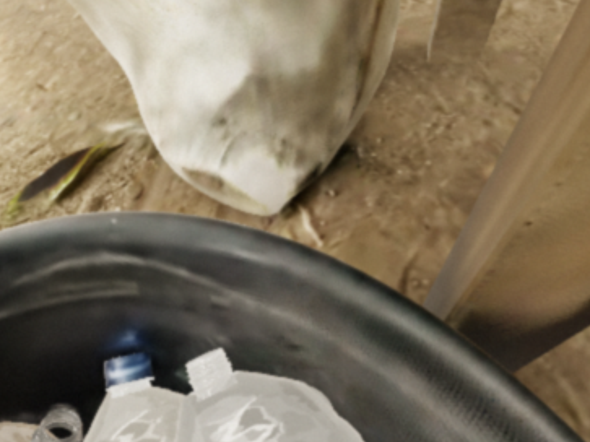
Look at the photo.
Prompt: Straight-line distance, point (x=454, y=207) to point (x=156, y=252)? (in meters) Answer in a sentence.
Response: It's about 0.300 m.

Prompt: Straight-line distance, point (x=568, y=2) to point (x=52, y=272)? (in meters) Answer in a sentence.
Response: It's about 0.683 m.

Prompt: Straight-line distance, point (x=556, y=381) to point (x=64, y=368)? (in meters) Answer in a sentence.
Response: It's about 0.369 m.

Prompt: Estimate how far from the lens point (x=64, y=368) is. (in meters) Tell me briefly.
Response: 0.288 m.

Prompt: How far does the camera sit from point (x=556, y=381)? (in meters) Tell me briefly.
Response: Depth: 0.328 m.

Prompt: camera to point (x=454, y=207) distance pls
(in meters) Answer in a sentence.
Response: It's roughly 0.418 m from the lens.

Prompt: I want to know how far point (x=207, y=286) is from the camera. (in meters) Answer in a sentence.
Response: Point (x=207, y=286) sits about 0.238 m away.

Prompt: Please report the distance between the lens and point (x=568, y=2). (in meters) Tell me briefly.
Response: About 0.578 m from the camera.

